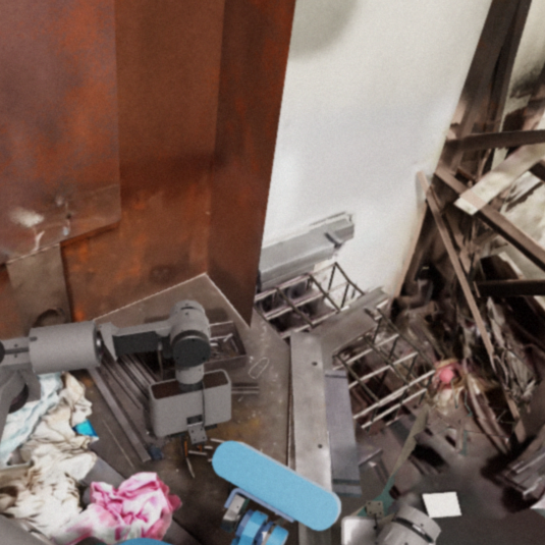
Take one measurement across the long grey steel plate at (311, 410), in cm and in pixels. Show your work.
Physical span ≈ 7.0 cm
Edge pixels: (292, 412), (325, 409)
Span in pixels = √((325 − 292)² + (412 − 409)²) = 33 px
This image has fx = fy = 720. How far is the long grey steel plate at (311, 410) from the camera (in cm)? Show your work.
Distance = focal length × physical span / span in pixels = 720 × 7.0 / 33 = 152.7 cm
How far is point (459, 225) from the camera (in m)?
2.434
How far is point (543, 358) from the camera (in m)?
2.593
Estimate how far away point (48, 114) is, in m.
1.090
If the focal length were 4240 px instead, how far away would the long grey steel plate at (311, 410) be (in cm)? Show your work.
Distance = focal length × physical span / span in pixels = 4240 × 7.0 / 33 = 899.4 cm
